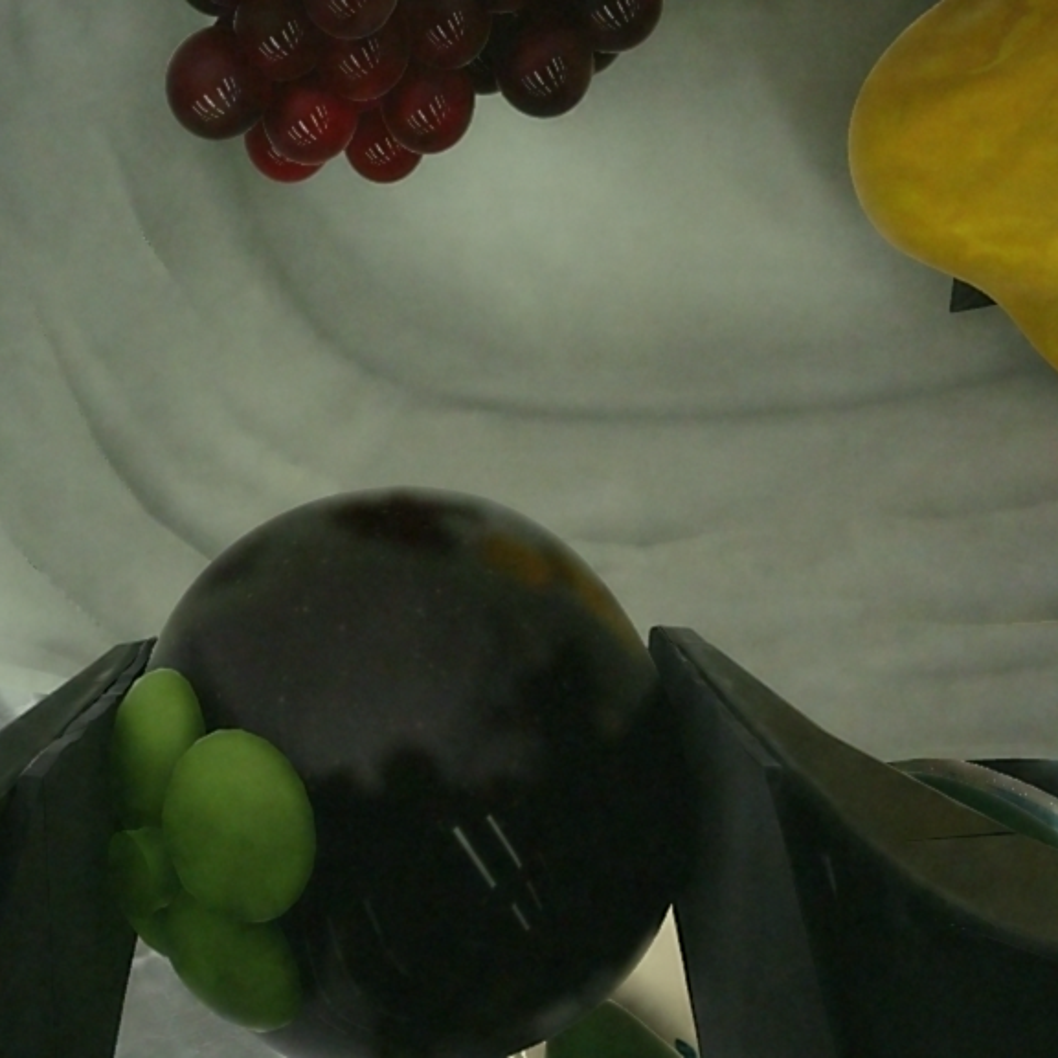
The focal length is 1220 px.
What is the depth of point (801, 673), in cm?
21.7
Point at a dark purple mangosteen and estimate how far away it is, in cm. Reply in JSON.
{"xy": [337, 834], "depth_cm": 10.7}
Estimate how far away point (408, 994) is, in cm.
11.0
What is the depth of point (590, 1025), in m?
0.380
